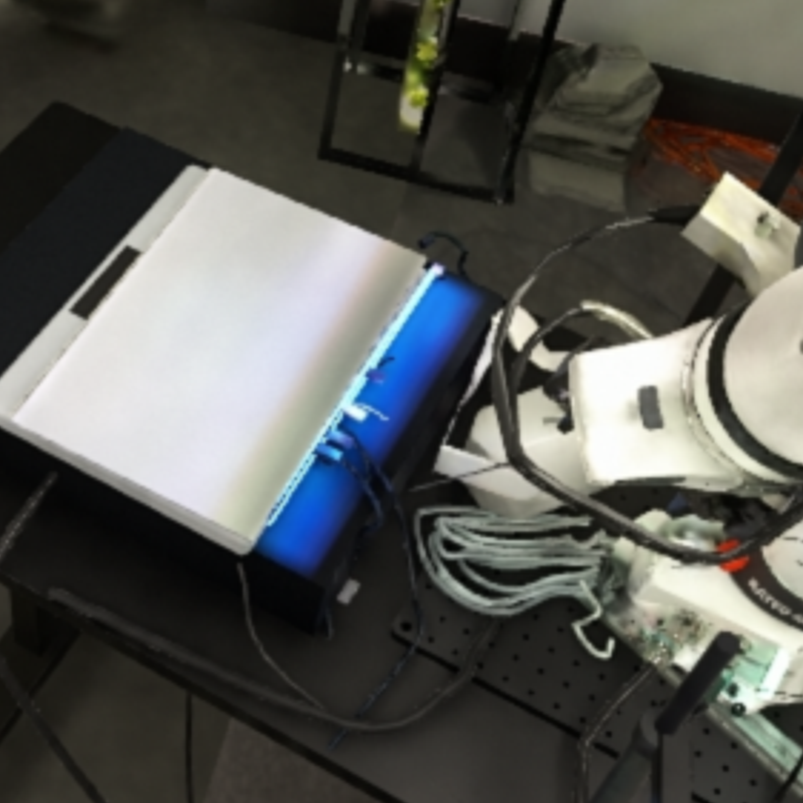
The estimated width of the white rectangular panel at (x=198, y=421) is 31 cm.
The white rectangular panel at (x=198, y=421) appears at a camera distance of 132 cm.
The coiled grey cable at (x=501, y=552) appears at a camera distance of 136 cm.
